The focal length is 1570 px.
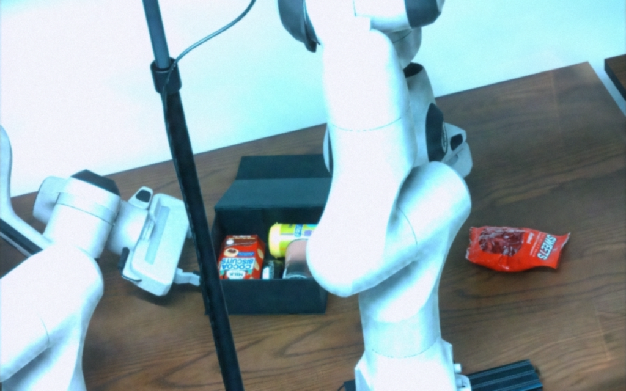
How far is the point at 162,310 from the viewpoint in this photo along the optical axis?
8.554 feet

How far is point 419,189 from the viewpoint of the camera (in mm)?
2101

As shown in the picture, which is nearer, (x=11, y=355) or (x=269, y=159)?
(x=11, y=355)

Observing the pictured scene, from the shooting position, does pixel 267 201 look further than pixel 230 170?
No

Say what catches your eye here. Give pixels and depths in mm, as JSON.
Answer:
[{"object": "cable", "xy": [224, 27], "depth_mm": 1851}, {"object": "red candy bag", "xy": [515, 243], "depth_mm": 2584}]

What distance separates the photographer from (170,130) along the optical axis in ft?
6.32

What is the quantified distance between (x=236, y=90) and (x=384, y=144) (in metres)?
1.00

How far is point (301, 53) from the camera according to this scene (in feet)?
9.62

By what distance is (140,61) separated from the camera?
9.402 feet

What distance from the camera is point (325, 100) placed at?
198.9 cm

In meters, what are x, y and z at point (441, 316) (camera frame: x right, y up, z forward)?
(0.206, -0.194, 2.515)

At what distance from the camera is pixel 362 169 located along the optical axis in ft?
6.58

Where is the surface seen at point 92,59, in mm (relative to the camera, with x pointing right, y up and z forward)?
(-399, 246, 2841)

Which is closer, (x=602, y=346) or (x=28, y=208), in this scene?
(x=602, y=346)

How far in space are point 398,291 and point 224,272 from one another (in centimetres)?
50.4

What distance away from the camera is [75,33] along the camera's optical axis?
2.80 meters

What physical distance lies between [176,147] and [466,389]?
602 millimetres

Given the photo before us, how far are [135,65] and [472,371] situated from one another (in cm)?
88.9
